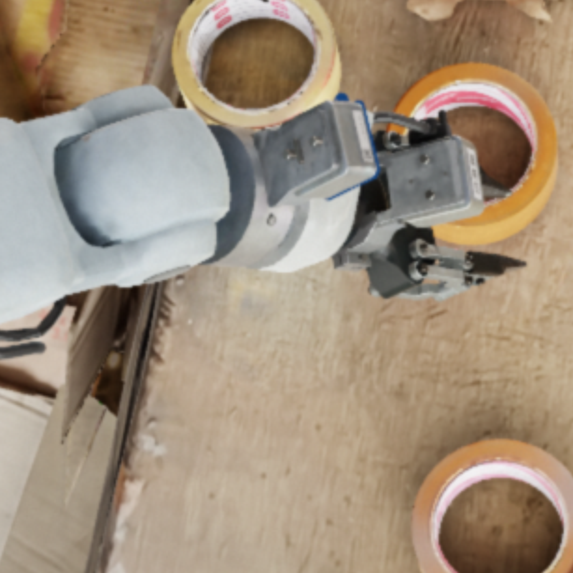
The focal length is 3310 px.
estimated 3D distance, pixel 34,6 to pixel 355,174 - 0.71 metres.
pixel 320,211 camera distance - 1.77 metres.
estimated depth of pixel 34,6 - 2.37 metres.
